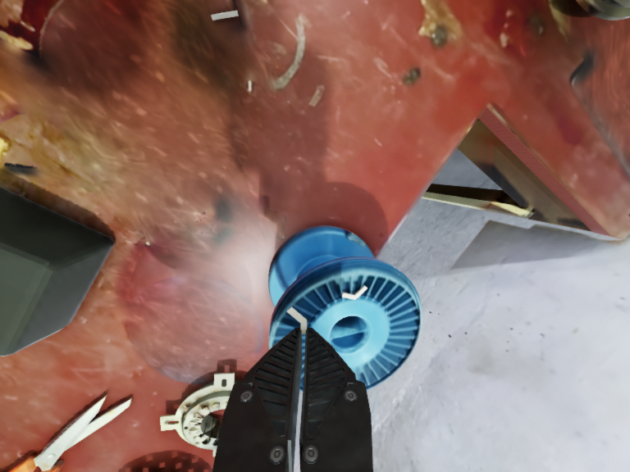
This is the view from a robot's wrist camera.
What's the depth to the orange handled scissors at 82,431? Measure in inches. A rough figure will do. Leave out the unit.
10
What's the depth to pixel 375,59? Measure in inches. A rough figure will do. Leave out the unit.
8
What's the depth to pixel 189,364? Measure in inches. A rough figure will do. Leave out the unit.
11
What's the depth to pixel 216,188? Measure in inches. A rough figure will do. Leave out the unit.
8
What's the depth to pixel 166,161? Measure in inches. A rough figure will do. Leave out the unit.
8
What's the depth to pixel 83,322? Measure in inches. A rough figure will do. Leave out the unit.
9
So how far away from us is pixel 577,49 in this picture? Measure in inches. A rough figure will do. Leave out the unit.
10
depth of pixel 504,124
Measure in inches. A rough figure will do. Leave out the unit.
10
